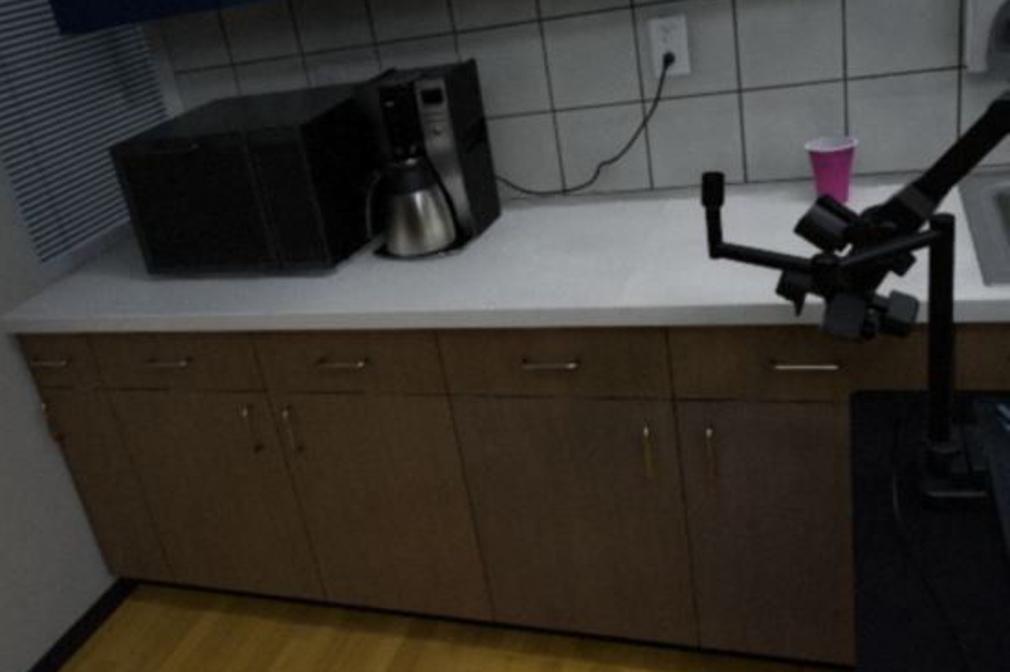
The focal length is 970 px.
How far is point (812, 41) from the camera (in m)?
1.94
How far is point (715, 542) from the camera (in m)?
1.83
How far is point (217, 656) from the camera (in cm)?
234.2
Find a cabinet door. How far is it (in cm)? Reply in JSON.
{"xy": [226, 482], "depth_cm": 225.4}
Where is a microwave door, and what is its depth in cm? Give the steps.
Pixel: (202, 189)
Opposite edges: (177, 139), (212, 272)
Apparent size = sqrt((212 - 177)**2 + (272 - 139)**2) = 138 px
Actual size ~ 30.6 cm
Depth = focal length * actual size / apparent size = 970 * 30.6 / 138 = 215.1 cm
